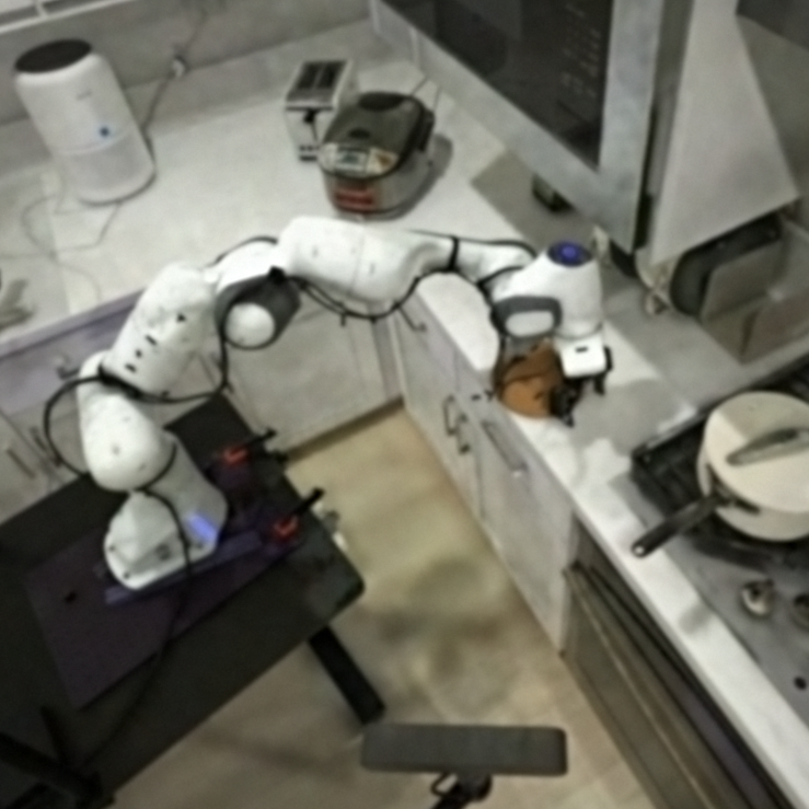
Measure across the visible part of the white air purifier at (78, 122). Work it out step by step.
Physical size ≈ 21.4 cm
Edge pixels: (44, 140), (124, 99)
Size in pixels = √((124 - 44)² + (140 - 99)²) = 90 px
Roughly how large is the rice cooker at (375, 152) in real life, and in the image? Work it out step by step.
Physical size ≈ 32.3 cm
Edge pixels: (369, 216), (381, 90)
Size in pixels = √((381 - 369)² + (216 - 90)²) = 127 px
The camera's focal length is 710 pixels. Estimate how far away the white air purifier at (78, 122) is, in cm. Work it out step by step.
Distance from the camera = focal length · physical size / size in pixels = 710 · 21.4 / 90 = 168.8 cm
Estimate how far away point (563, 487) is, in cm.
121.7
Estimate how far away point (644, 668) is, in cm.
123.7
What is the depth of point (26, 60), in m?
1.688
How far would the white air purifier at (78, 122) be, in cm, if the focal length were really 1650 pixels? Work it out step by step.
Distance from the camera = focal length · physical size / size in pixels = 1650 · 21.4 / 90 = 392.3 cm
